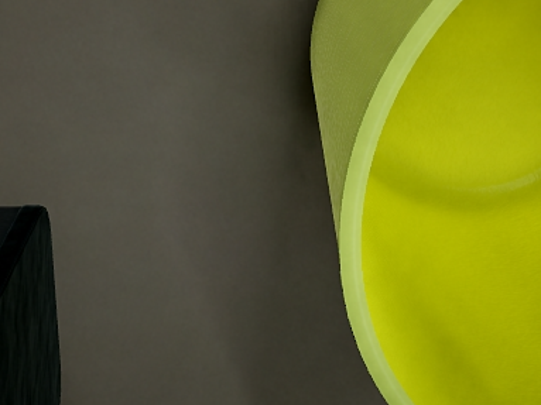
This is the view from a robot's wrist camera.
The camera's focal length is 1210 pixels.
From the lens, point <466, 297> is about eighteen centimetres away.
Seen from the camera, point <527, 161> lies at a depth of twenty-one centimetres.
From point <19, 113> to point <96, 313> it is four centimetres.
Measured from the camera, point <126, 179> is twenty-one centimetres away.
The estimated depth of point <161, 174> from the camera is twenty-one centimetres.
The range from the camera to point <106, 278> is twenty-one centimetres.
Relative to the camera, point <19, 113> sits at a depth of twenty centimetres.
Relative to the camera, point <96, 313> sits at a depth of twenty-one centimetres.
